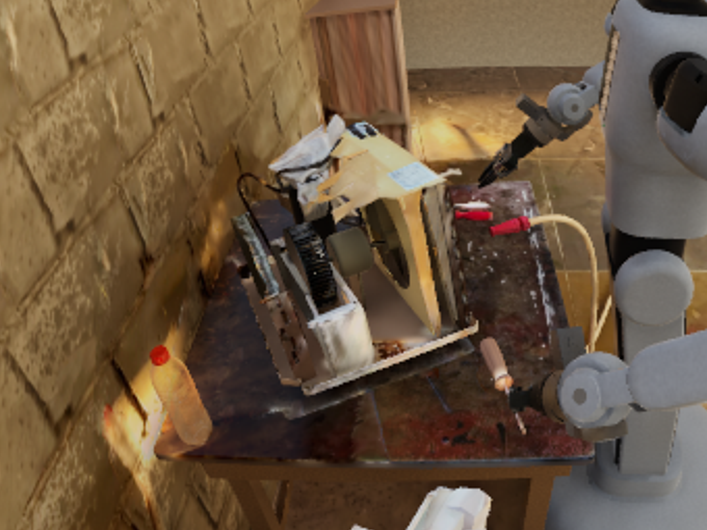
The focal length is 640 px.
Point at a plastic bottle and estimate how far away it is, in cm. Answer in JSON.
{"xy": [173, 379], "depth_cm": 103.0}
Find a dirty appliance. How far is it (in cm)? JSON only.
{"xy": [335, 316], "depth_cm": 106.5}
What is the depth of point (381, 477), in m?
1.090
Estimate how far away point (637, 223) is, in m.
0.919
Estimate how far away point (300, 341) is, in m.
1.086
